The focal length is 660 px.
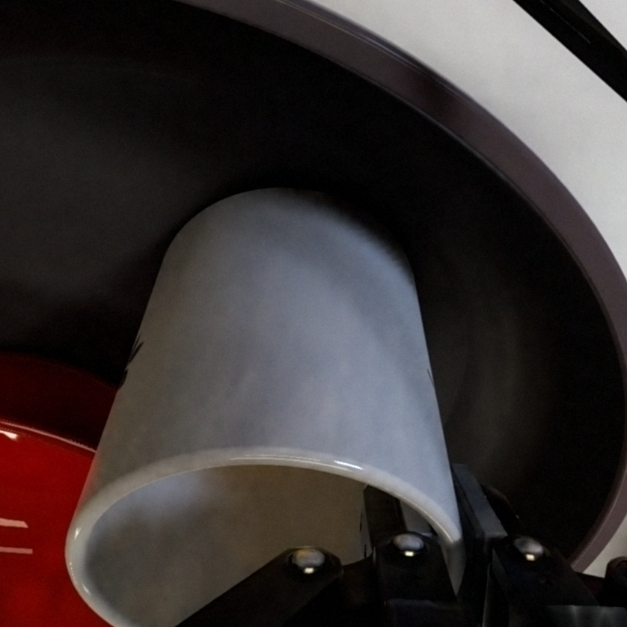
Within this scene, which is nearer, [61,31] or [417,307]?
[61,31]

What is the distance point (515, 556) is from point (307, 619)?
0.040 metres

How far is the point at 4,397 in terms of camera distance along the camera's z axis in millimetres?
192

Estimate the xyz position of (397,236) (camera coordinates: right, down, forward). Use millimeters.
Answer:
(26, -24, 202)

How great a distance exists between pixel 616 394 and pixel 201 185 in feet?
0.422

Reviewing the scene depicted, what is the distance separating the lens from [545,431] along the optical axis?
227 millimetres

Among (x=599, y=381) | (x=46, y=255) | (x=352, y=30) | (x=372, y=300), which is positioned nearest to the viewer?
(x=352, y=30)

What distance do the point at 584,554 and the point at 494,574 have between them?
115mm

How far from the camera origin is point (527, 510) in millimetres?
242

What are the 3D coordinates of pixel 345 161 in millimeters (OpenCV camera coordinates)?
(9, -43, 186)

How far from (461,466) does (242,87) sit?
0.365 ft

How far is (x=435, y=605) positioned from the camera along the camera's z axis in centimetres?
9.5

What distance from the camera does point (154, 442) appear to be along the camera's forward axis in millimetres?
119

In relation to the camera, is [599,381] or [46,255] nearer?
[599,381]

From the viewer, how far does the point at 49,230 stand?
0.667 ft

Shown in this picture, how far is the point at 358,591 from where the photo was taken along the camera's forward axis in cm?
11.4

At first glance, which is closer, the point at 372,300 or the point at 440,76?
the point at 440,76

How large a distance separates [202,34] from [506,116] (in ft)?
0.278

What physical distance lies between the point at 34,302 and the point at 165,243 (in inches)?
2.11

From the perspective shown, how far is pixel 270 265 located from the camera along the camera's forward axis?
155 mm

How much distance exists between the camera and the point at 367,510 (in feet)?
0.467

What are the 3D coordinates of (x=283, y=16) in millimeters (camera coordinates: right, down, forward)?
(-5, -49, 108)

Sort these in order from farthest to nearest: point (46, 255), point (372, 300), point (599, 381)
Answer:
point (46, 255) → point (599, 381) → point (372, 300)
